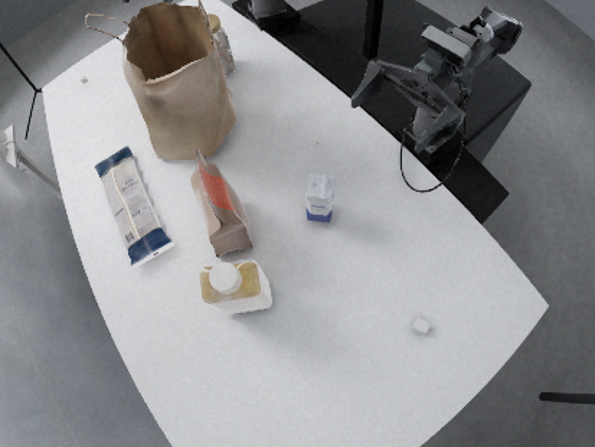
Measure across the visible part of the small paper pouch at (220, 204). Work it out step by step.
Actual span ~ 16.2 cm
Opposite edges: (206, 161), (235, 249)
Apparent span = sqrt((235 - 206)**2 + (249 - 161)**2) = 93 px
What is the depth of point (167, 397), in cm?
47.7
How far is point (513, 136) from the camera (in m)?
1.501
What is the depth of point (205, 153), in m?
0.689
